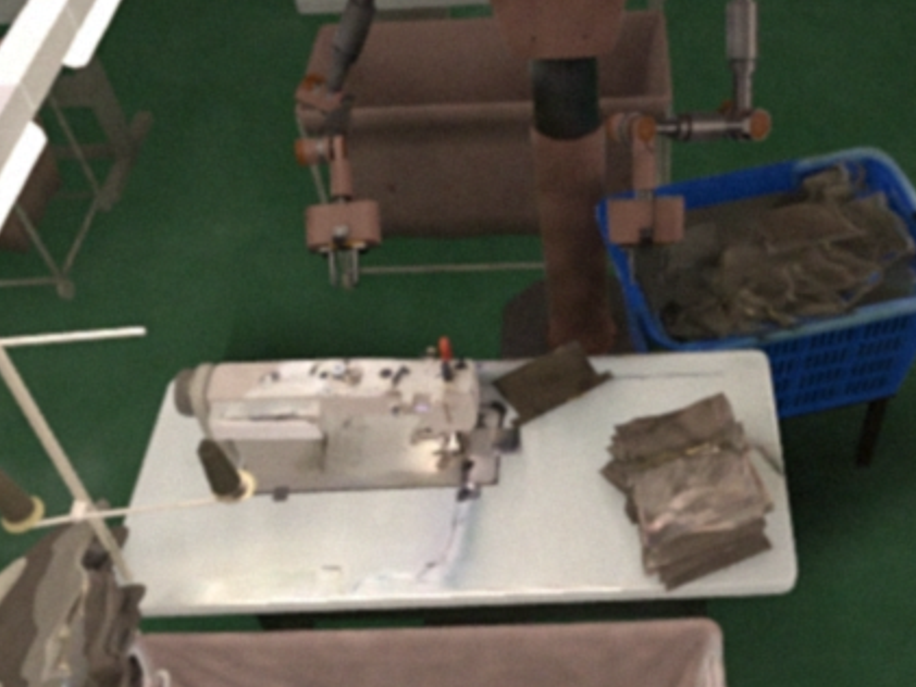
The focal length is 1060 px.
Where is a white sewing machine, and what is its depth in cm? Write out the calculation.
Location: (307, 411)
Edge pixels: (198, 423), (500, 416)
Apparent size = √((500 − 198)² + (423 − 416)²) = 302 px
Actual size ≈ 54.9 cm
Distance = focal length × actual size ÷ apparent size = 1060 × 54.9 ÷ 302 = 192.7 cm
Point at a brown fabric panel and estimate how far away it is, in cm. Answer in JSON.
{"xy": [536, 379], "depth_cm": 208.6}
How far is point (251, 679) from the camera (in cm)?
189.0
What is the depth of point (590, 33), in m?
2.26
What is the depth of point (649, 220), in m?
2.05
